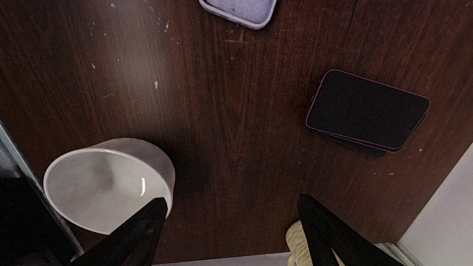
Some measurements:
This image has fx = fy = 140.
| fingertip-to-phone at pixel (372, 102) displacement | 0.171m right; 0.033m up; 0.106m forward |
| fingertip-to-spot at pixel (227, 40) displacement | 0.004m left; 0.099m up; 0.128m forward |
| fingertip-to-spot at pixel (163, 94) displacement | 0.083m left; 0.042m up; 0.117m forward |
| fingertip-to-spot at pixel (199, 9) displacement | 0.032m left; 0.125m up; 0.129m forward |
